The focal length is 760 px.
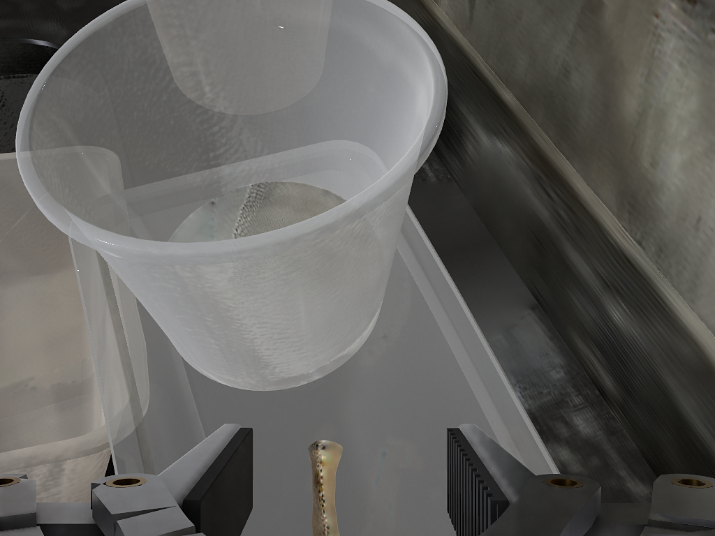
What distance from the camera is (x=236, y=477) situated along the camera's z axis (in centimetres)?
16.1

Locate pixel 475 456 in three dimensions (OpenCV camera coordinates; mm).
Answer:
(24, 39, 156)

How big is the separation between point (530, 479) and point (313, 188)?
180 mm

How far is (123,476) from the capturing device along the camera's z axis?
0.391 ft

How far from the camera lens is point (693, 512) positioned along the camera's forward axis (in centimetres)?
10.1

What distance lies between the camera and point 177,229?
269 millimetres

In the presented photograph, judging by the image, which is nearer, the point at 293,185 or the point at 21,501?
the point at 21,501

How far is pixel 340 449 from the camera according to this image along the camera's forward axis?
229 millimetres

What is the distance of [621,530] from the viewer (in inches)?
4.33

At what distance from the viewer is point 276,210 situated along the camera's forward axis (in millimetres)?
277

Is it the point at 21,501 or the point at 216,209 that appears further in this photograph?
the point at 216,209

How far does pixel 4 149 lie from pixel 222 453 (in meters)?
0.321

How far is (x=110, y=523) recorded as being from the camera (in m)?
0.100

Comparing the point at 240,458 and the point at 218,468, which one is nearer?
the point at 218,468

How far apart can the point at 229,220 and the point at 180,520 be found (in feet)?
0.607

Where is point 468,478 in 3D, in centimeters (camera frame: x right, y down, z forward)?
(2.2, 4.2, 15.0)

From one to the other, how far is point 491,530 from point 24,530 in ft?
0.189
